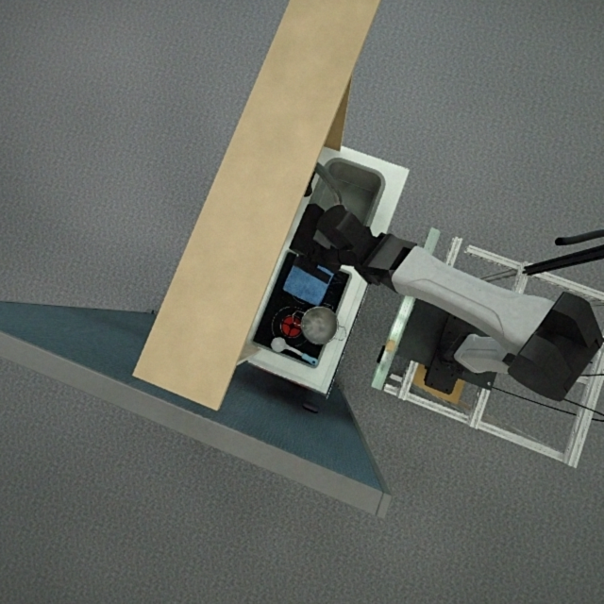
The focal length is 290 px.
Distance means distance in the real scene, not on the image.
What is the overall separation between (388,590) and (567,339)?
5.201 ft

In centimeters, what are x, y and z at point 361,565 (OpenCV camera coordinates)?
(27.5, 120.9, 131.8)

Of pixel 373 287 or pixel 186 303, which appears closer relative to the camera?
pixel 186 303

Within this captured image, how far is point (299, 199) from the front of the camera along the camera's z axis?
36.0 cm

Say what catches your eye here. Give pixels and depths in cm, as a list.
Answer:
- silver pan (327,323): 76.9 cm

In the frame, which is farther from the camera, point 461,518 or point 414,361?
point 461,518

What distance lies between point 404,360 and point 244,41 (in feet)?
6.169

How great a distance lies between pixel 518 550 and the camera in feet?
4.264

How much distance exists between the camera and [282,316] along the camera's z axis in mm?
778

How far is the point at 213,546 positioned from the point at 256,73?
7.816 feet

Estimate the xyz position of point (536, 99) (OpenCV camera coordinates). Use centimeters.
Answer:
(119.8, -103.4, 146.8)

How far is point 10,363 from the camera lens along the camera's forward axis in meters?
1.452

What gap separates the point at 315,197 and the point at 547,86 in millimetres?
1610

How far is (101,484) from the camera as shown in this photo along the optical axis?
1388mm

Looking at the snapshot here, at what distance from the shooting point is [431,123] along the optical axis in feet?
4.847

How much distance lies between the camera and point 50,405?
1428 mm

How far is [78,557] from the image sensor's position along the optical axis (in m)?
1.364
